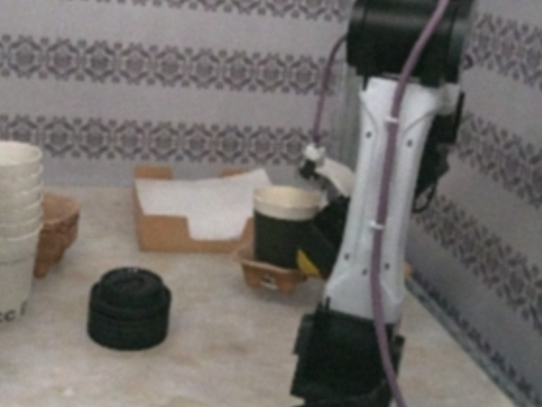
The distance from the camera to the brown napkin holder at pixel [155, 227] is 1.110 m.
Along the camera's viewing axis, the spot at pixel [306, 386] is 0.691 m out.
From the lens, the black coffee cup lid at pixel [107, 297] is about 0.873 m away.
